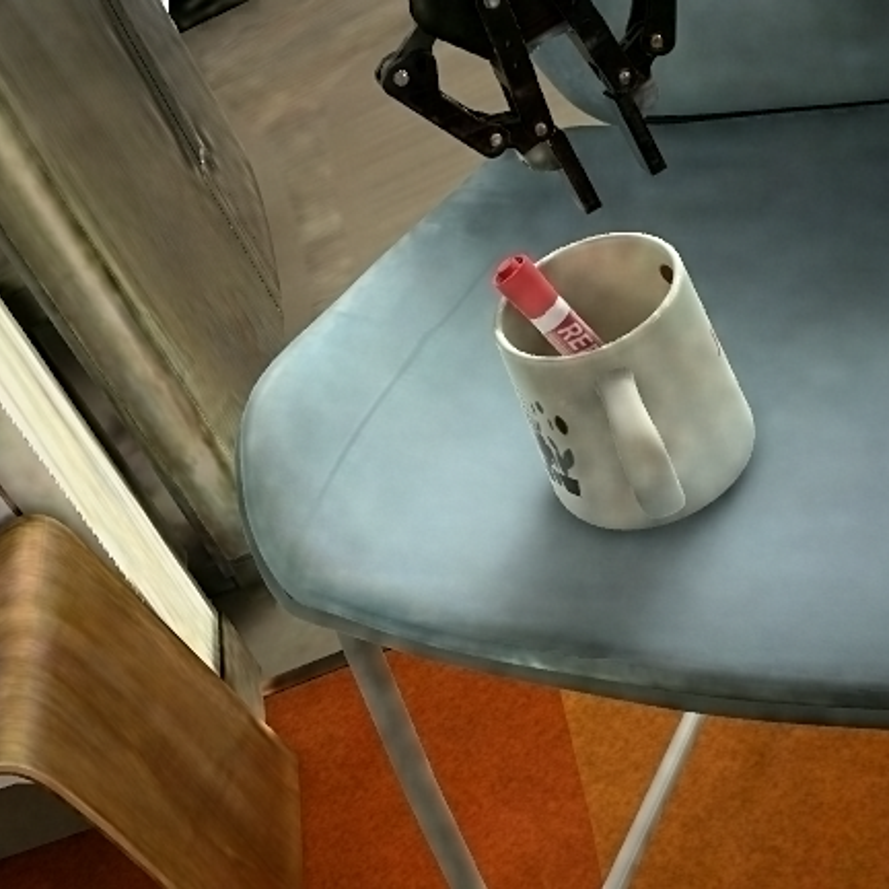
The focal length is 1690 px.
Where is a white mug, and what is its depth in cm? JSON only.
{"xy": [657, 455], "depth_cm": 68.9}
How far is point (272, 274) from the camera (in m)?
2.179
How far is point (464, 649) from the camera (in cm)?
78.7
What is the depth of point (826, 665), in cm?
67.3
